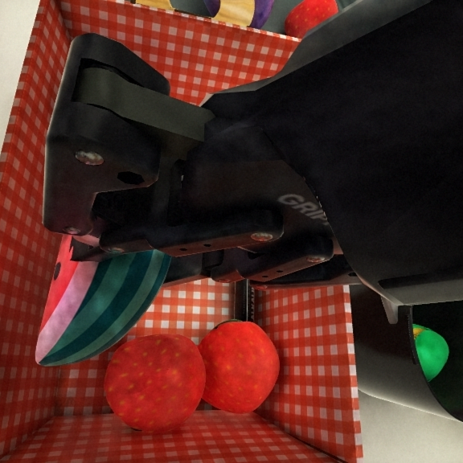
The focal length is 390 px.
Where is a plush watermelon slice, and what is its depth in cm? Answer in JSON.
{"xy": [88, 328], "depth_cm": 15.8}
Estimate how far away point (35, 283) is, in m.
0.21
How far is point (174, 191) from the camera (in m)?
0.12
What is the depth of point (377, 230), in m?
0.07
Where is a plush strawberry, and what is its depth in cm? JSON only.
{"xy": [162, 383], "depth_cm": 19.7}
